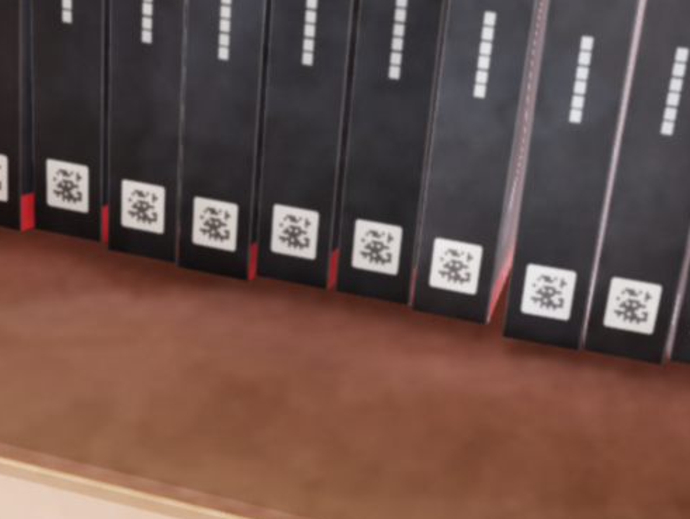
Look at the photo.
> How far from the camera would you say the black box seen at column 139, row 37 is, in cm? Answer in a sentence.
In camera coordinates, the black box seen at column 139, row 37 has a depth of 26.9 cm.
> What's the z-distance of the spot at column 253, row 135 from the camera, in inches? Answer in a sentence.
The spot at column 253, row 135 appears at a camera distance of 10.5 in.
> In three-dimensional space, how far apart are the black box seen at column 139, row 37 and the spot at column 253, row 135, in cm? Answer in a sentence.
In the real scene, the black box seen at column 139, row 37 and the spot at column 253, row 135 are separated by 5.1 cm, point to point.
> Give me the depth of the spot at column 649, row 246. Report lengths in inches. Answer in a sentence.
The z-distance from the camera to the spot at column 649, row 246 is 9.1 in.
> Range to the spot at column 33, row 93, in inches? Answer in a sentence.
From where the picture was taken, the spot at column 33, row 93 is about 11.4 in away.
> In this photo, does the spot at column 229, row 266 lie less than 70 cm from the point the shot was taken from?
yes
